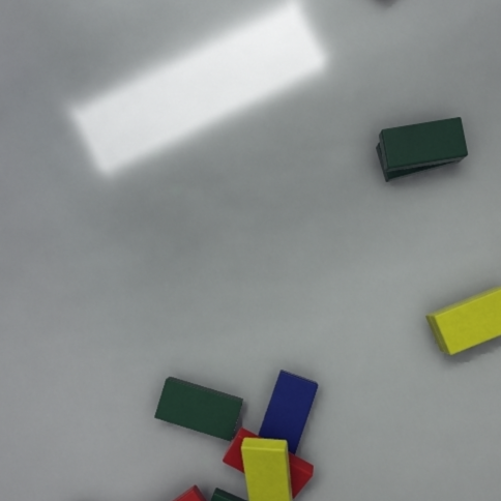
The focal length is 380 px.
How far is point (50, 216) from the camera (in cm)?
21.5
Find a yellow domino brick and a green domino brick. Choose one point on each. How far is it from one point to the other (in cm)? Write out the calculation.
Yellow domino brick: at (485, 317), depth: about 19.2 cm
Green domino brick: at (193, 415), depth: about 19.9 cm
Difference in the image plane: about 15.7 cm
Depth difference = 19.9 - 19.2 = 0.7 cm
Straight-line distance = sqrt(difference in the image plane^2 + depth difference^2) = sqrt(15.7^2 + 0.7^2) = 15.7 cm
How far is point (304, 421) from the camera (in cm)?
19.7
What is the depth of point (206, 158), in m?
0.216
